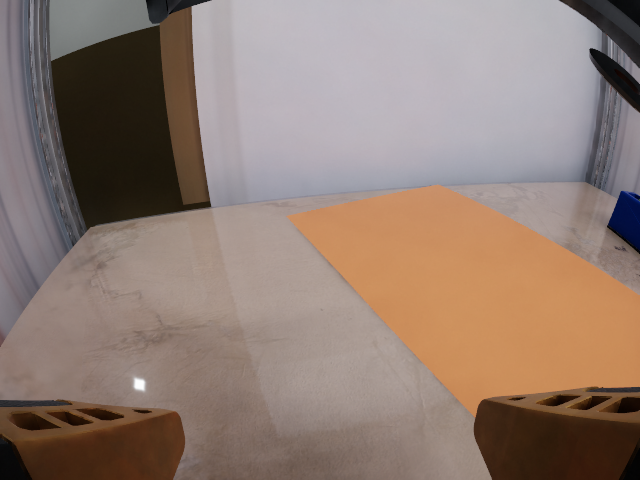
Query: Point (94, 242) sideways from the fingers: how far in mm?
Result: 328 mm to the left
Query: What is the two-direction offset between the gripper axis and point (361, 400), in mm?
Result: 21 mm to the right, 37 mm down
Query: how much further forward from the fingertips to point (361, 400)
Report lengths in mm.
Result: approx. 87 mm
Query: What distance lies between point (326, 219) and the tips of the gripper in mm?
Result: approx. 315 mm
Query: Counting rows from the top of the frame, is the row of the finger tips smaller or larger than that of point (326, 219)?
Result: larger
